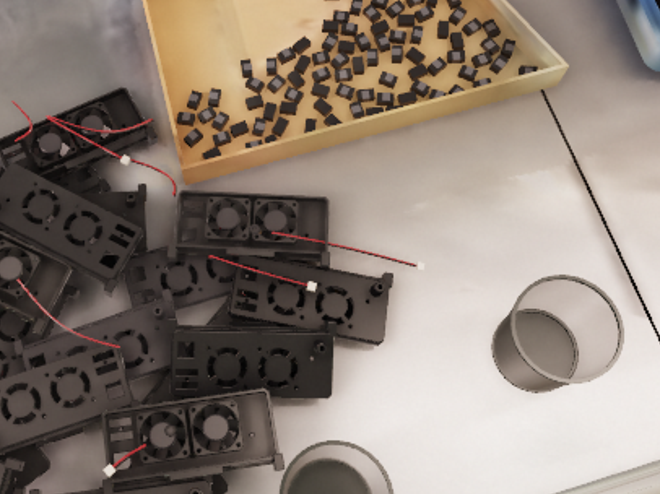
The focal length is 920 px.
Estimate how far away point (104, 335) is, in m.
0.799
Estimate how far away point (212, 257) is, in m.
0.793
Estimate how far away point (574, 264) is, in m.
0.825
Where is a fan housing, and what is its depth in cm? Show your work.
Pixel: (286, 299)
Endpoints: (230, 289), (386, 309)
Span in pixels = sqrt((386 - 230)**2 + (309 - 289)**2) = 157 px
Physical span ~ 13.7 cm
Distance from the camera = focal length * physical span / span in pixels = 920 * 13.7 / 157 = 80.3 cm
